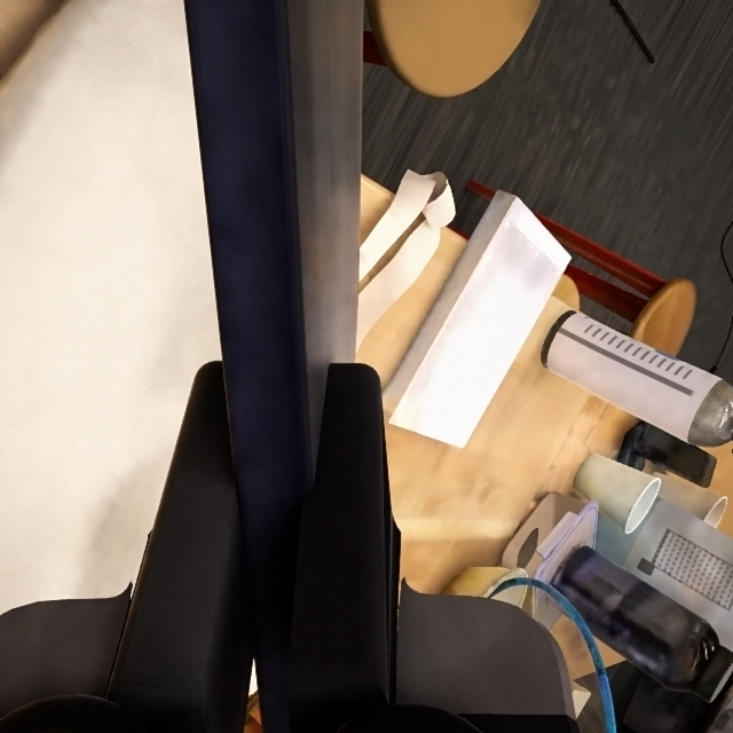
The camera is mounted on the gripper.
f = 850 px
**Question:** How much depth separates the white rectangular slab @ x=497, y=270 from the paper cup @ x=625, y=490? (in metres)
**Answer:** The paper cup @ x=625, y=490 is farther by 0.391 m.

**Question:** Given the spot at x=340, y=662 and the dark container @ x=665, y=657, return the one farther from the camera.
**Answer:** The dark container @ x=665, y=657, by depth.

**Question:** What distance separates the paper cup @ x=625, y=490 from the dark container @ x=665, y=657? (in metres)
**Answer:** roughly 0.216 m

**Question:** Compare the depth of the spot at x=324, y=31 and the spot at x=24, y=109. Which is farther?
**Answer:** The spot at x=24, y=109, I'd say.

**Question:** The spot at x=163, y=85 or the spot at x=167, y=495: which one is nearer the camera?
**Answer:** The spot at x=167, y=495 is the nearer one.

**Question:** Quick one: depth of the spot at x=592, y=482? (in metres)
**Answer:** It's roughly 1.144 m from the lens.

